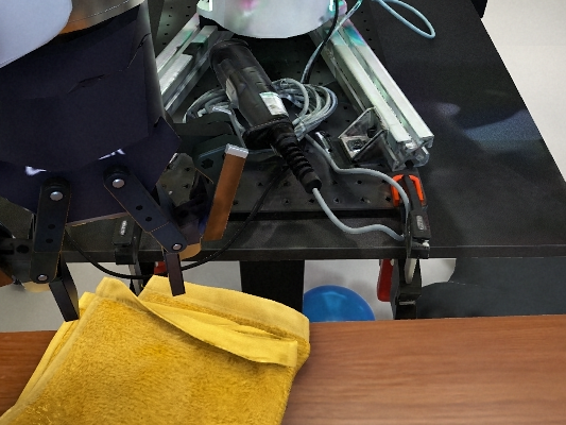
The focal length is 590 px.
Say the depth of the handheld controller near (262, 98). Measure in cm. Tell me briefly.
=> I'd estimate 61.3 centimetres.
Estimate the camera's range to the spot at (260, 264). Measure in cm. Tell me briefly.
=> Around 68.7 centimetres.
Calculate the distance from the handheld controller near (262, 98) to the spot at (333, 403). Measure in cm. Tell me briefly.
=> Approximately 33.2 centimetres.
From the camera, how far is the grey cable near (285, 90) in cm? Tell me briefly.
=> Roughly 67.9 centimetres from the viewpoint.
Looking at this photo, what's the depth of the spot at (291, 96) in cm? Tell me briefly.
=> It's roughly 67.7 centimetres from the lens.
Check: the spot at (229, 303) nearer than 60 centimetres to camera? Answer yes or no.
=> yes
